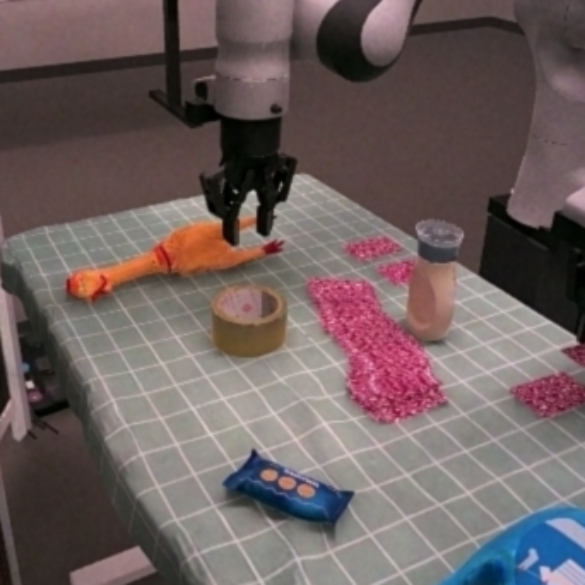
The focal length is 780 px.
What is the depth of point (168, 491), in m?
0.773
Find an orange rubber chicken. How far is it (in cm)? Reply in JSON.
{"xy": [177, 252], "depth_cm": 113.5}
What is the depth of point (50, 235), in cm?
128.6
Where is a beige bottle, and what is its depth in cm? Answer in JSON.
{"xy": [425, 296], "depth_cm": 98.2}
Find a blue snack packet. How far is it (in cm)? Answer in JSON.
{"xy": [267, 486], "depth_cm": 74.0}
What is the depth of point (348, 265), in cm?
118.9
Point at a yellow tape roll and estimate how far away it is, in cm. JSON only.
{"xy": [245, 307], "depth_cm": 104.1}
